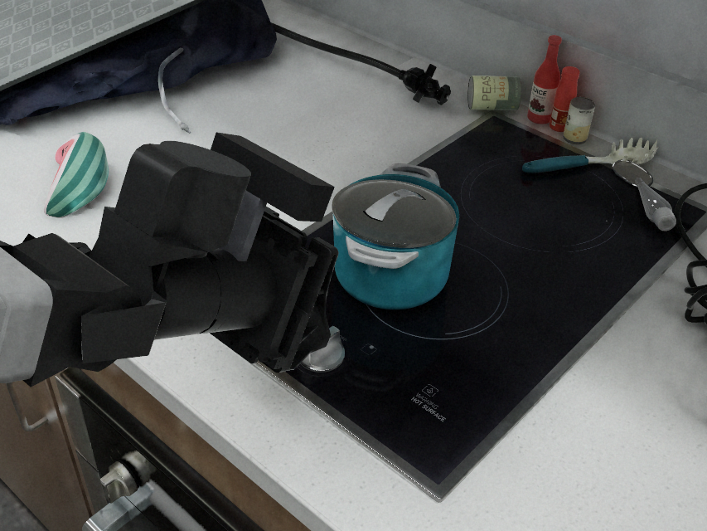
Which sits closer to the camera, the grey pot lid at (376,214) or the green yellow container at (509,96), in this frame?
the grey pot lid

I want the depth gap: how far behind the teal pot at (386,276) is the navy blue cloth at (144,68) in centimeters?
28.3 centimeters

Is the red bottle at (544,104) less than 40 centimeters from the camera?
no

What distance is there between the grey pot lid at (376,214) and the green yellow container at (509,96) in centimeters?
38.8 centimeters

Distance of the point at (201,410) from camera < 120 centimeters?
yes

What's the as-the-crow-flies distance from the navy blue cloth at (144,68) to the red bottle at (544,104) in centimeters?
48.7 centimeters

